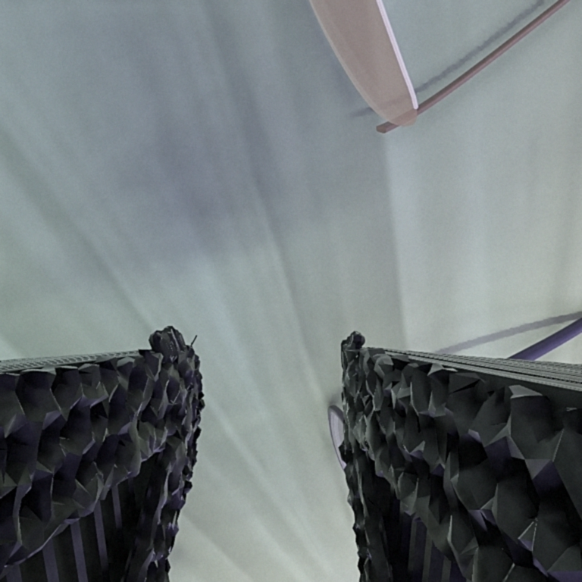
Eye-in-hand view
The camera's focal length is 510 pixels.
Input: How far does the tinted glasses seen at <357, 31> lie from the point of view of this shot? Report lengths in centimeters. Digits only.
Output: 10.1
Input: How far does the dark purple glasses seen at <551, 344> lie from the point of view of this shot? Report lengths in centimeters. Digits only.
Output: 20.4
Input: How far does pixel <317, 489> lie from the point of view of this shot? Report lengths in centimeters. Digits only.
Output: 25.0
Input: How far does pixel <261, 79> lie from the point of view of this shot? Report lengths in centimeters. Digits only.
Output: 12.9
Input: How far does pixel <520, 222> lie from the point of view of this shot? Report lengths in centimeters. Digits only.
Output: 18.1
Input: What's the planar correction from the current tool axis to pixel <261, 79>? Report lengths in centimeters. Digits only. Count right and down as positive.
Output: (-0.4, -5.5)
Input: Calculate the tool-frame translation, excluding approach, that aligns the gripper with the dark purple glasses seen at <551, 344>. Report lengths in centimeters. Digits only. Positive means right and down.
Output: (10.9, 3.9)
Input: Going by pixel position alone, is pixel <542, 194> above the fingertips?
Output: yes
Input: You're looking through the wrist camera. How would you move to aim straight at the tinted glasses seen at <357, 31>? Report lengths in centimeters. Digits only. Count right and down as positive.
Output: (1.7, -6.1)
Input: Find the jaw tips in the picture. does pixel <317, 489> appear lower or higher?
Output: lower
